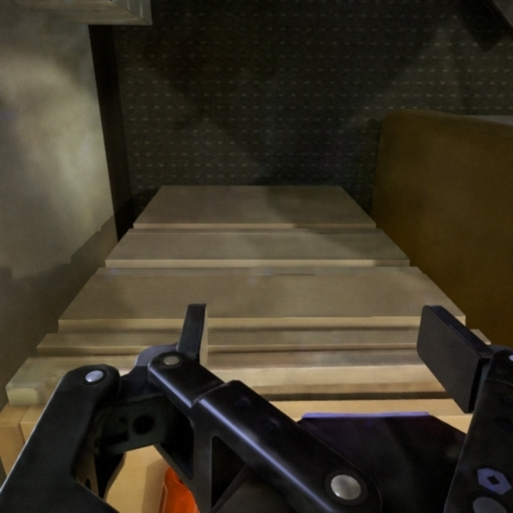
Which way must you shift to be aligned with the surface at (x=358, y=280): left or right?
Right.
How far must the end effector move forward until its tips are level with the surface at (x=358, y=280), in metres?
Approximately 0.269 metres.
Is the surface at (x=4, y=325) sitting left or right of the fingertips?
Left.
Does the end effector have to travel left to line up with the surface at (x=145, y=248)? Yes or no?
Yes.
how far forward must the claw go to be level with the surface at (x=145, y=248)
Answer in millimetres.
Approximately 372 millimetres.
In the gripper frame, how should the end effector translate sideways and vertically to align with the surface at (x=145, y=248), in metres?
Left: 0.151 metres / down: 0.081 metres.
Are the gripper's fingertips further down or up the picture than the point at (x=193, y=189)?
Down.
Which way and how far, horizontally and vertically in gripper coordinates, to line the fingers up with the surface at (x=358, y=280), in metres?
Right: 0.106 metres / down: 0.091 metres.
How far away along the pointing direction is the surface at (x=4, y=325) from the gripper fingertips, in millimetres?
Approximately 282 millimetres.
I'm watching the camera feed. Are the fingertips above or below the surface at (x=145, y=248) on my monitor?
Below.
